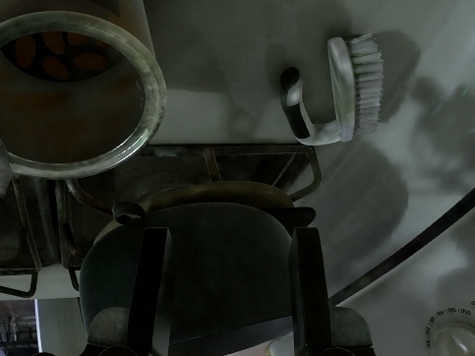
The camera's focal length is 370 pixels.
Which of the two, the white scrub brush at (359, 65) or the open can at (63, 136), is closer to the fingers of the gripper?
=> The open can
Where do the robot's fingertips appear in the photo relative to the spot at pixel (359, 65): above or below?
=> Below
